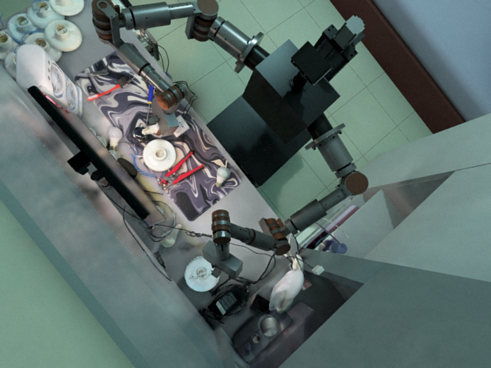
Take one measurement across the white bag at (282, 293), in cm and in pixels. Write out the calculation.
Actual span ≈ 18.4 cm
Opposite edges: (273, 309), (299, 269)
Span in pixels = √((299 - 273)² + (309 - 269)²) = 48 px
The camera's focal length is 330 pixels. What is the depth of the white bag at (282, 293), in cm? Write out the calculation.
Distance from the camera = focal length · actual span / span in pixels = 330 · 18.4 / 48 = 126.5 cm
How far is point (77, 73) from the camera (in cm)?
143.3
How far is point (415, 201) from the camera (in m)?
1.524
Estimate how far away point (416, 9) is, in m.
2.110
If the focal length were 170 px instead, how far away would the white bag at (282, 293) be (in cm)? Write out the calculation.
Distance from the camera = focal length · actual span / span in pixels = 170 · 18.4 / 48 = 65.2 cm
